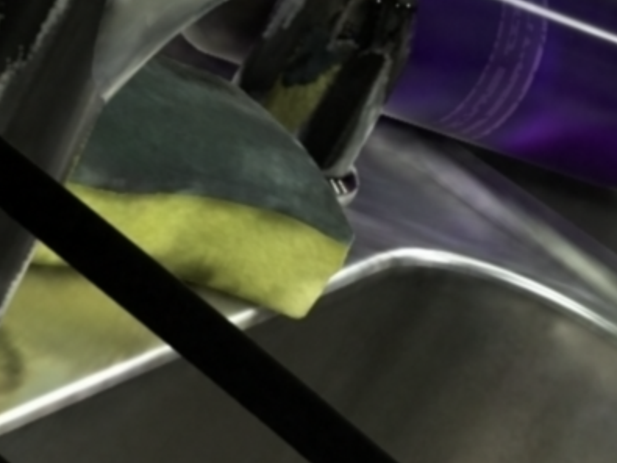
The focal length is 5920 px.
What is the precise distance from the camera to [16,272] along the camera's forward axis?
120.9cm

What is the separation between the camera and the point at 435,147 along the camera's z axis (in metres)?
1.455

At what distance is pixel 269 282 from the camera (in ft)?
4.331

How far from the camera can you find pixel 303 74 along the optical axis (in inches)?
54.34

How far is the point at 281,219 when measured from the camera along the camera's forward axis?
1.312 meters

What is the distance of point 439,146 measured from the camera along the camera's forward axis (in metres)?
1.457

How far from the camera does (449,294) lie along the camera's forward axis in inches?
55.66
